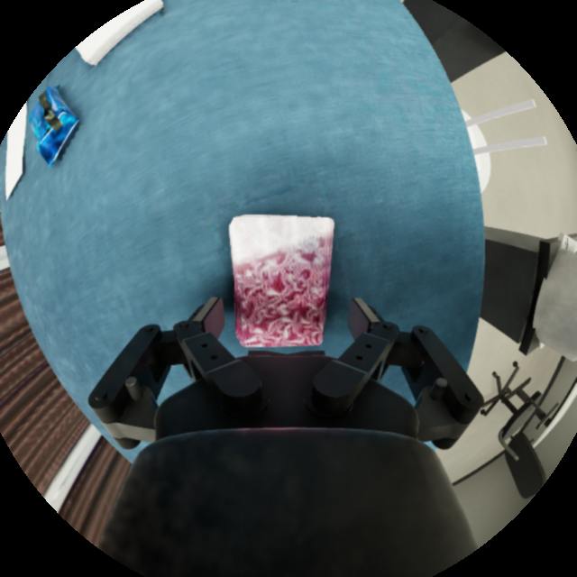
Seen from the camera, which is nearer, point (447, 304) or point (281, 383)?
point (281, 383)

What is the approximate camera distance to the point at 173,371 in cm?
18.2

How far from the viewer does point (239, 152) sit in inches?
4.99

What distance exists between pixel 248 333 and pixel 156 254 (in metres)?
0.092

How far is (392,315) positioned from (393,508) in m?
0.171

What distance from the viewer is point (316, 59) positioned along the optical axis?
10.1 cm

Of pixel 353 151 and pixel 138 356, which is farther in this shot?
pixel 353 151

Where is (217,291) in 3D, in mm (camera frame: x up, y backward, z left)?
(-2, -158, 52)

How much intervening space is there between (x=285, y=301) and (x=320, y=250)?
0.040 metres

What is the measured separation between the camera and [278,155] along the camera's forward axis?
0.421 ft

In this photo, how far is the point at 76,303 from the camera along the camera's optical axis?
0.518ft

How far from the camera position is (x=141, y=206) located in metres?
0.135

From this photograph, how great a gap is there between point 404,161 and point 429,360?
136 millimetres

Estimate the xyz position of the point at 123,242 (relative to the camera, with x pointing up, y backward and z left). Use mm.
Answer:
(37, -143, 133)

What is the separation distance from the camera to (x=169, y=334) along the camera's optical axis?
0.101 metres

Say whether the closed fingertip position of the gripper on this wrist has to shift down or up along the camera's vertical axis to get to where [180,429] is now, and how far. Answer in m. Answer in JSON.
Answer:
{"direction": "down", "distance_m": 0.025}

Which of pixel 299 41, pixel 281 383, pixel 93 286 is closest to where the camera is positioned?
pixel 281 383

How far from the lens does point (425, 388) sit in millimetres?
69

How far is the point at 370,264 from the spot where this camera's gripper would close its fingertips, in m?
0.069

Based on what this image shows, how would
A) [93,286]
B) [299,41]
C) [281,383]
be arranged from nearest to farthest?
[281,383] < [299,41] < [93,286]

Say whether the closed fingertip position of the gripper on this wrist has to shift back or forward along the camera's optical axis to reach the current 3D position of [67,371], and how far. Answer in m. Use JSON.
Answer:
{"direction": "forward", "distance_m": 0.039}

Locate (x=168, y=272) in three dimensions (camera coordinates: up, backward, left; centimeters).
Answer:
(1.2, -15.2, 9.2)

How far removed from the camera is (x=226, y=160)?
128mm

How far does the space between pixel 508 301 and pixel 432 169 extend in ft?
0.867

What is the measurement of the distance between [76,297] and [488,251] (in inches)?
21.79

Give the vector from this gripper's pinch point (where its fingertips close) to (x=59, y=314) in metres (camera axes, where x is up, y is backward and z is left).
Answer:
(-0.017, -0.009, 0.272)
